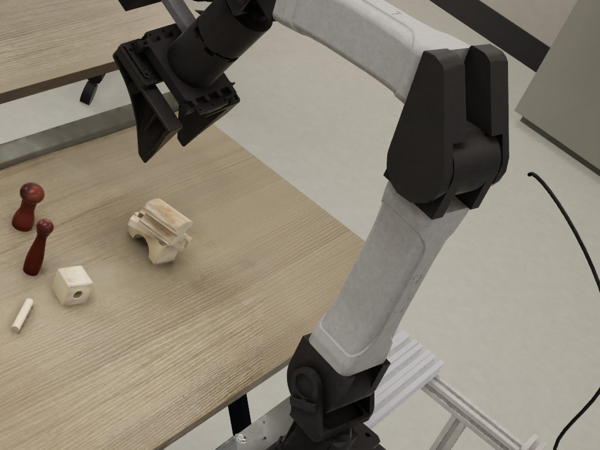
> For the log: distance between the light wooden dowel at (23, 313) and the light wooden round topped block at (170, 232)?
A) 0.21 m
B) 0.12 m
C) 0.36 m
A
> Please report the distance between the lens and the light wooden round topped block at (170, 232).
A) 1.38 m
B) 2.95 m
A
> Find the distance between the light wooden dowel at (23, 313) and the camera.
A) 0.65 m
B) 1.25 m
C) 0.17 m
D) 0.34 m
B
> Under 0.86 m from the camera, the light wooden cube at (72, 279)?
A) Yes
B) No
B
